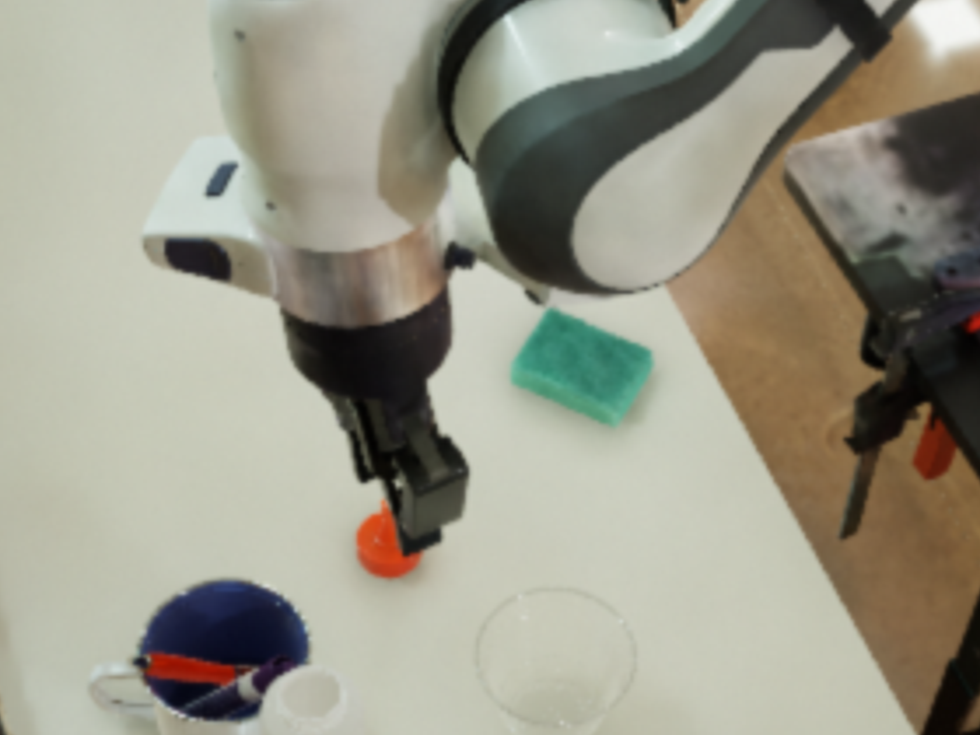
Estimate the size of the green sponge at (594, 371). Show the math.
Physical size ≈ 8.5 cm
Opposite edges: (525, 342), (639, 391)
Size in the image = √((639 - 525)² + (391 - 342)²) = 124 px
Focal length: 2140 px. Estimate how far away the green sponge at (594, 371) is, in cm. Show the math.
Distance from the camera = focal length × physical size / size in the image = 2140 × 8.5 / 124 = 146.7 cm
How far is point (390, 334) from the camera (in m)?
0.92
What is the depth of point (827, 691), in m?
1.35
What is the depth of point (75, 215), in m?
1.50
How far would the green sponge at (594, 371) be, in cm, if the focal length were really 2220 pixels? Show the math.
Distance from the camera = focal length × physical size / size in the image = 2220 × 8.5 / 124 = 152.2 cm
